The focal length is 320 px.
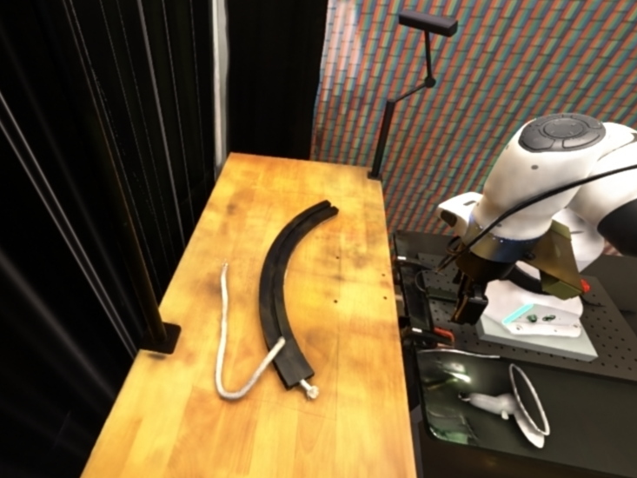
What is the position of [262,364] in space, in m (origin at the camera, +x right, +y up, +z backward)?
(-0.137, -0.267, -0.654)

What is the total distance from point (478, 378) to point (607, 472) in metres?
0.23

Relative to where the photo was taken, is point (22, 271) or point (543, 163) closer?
point (543, 163)

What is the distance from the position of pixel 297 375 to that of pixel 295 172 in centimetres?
82.2

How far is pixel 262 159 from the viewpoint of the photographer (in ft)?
4.33

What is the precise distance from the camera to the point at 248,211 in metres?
1.07

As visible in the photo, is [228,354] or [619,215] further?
[228,354]

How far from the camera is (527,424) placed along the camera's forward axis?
2.354 ft

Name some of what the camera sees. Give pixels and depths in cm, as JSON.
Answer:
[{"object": "white rope", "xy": [251, 381], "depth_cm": 63.3}, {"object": "black curved track", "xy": [322, 212], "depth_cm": 108.7}]

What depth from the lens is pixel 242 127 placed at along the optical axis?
4.236 feet

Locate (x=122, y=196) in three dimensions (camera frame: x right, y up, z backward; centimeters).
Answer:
(-30.5, 6.5, -42.9)

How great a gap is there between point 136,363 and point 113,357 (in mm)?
349

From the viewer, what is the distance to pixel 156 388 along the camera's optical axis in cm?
60.3

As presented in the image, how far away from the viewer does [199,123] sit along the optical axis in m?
1.15

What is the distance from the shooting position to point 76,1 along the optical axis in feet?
1.92

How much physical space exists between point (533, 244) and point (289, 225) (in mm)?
625

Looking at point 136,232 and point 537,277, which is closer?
point 537,277

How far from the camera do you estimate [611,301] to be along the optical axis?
1.03 m
